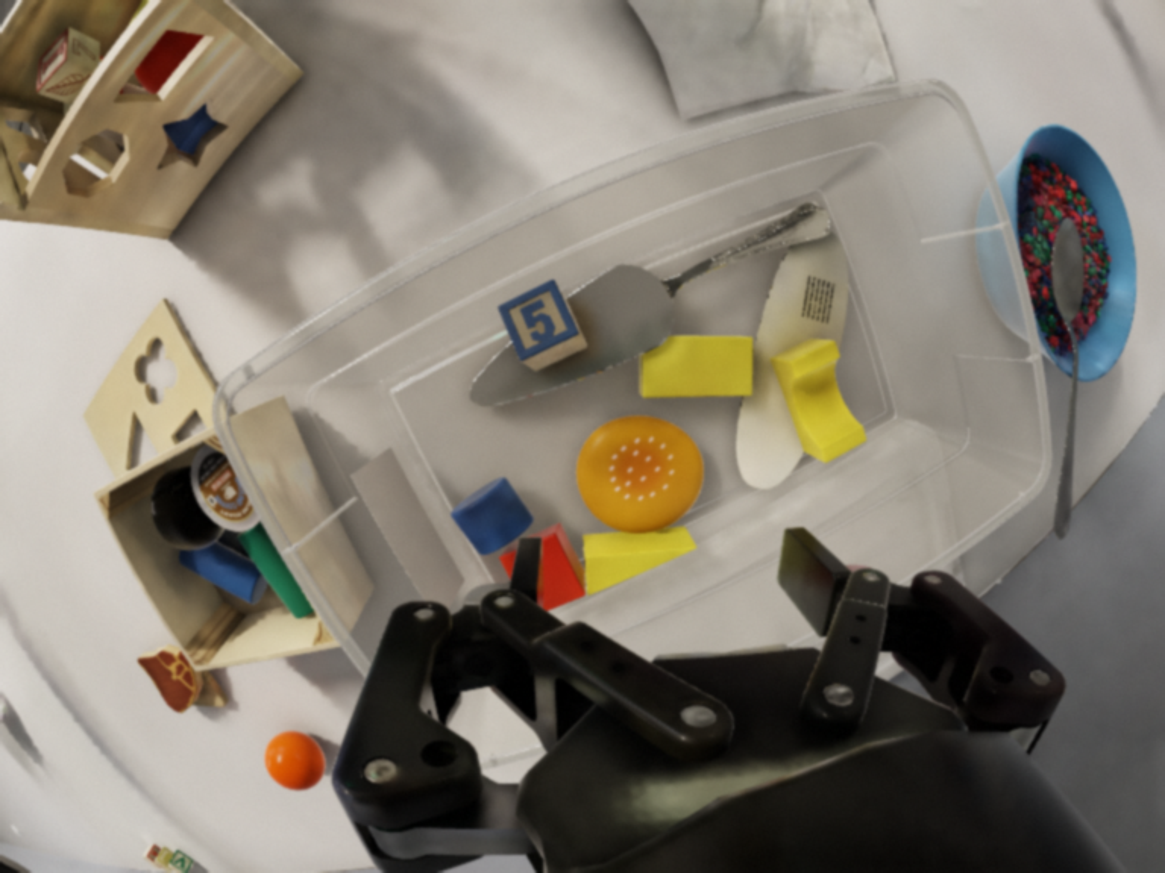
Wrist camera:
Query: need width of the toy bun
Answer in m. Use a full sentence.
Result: The width across the toy bun works out to 0.07 meters.
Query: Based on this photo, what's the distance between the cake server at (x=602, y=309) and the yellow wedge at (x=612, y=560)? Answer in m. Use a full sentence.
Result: The distance separating the cake server at (x=602, y=309) and the yellow wedge at (x=612, y=560) is roughly 0.13 meters.
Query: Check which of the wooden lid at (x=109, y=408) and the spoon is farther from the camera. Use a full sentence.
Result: Comparing how far the wooden lid at (x=109, y=408) and the spoon are from the camera, the farther is the wooden lid.
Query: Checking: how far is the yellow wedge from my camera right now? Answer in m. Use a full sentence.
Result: The z-distance from the camera to the yellow wedge is 0.26 meters.
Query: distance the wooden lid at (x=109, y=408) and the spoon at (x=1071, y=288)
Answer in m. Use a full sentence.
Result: Measured point to point, the wooden lid at (x=109, y=408) and the spoon at (x=1071, y=288) are 0.68 meters apart.
